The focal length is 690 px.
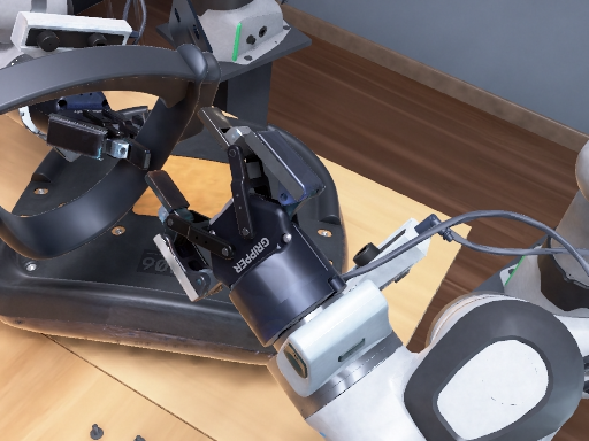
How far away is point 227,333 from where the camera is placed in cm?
78.4

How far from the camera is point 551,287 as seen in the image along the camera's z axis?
86.3 centimetres

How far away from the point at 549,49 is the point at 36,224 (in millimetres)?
1975

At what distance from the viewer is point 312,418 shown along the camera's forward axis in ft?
1.525

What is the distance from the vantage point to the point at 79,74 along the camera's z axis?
0.495 m

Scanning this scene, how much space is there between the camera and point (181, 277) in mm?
537

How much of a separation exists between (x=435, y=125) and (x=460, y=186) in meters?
0.298

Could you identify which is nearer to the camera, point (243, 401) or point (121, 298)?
point (121, 298)

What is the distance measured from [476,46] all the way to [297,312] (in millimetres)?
2123

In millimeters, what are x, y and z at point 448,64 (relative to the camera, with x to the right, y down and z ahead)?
(551, -559, 2489)

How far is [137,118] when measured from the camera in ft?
2.549

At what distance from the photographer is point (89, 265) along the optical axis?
85.1cm

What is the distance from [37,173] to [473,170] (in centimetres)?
163.4

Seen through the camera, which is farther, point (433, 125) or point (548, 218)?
point (433, 125)

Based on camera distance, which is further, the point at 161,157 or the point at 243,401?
the point at 243,401

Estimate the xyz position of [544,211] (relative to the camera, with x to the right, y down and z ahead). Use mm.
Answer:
(791, -27, 2193)

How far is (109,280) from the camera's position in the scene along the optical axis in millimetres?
829

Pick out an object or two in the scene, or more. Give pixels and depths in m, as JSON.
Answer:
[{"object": "black armrest", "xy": [68, 230], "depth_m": 0.721}]
